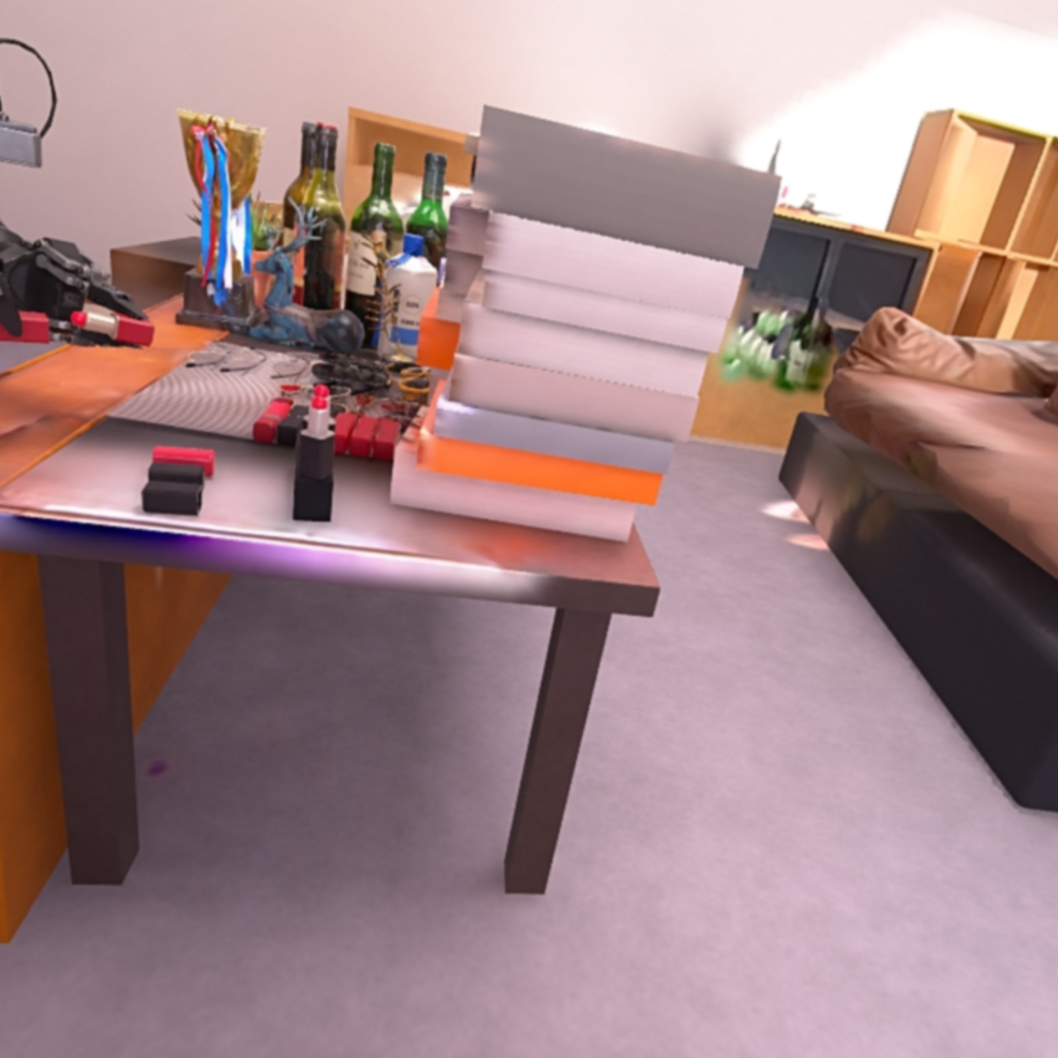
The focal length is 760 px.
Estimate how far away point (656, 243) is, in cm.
57.5
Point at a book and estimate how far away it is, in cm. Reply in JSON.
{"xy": [626, 263], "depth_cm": 57.5}
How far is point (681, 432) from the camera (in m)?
0.657
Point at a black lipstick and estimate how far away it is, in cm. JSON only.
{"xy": [313, 454], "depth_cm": 61.8}
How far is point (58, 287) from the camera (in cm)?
68.1
